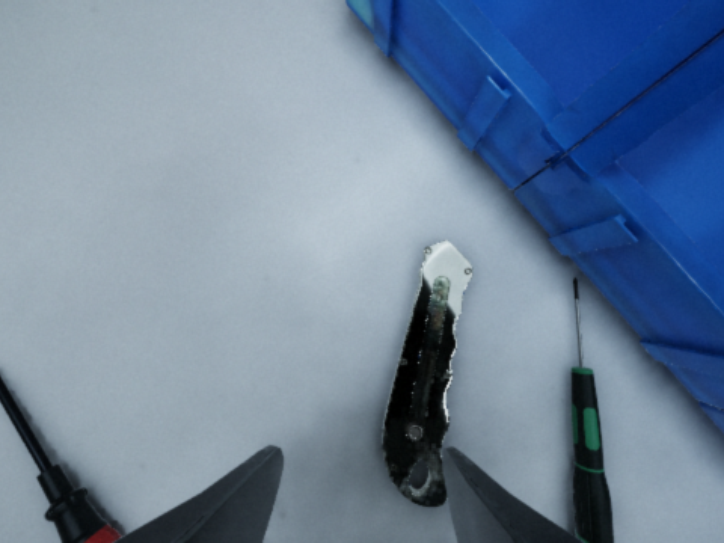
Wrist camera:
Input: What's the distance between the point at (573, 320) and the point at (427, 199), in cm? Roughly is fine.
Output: Around 11 centimetres.
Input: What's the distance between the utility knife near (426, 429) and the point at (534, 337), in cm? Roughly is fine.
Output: Around 8 centimetres.
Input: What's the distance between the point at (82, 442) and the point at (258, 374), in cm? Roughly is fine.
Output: Around 11 centimetres.
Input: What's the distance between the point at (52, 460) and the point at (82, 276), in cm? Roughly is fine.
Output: Around 11 centimetres.
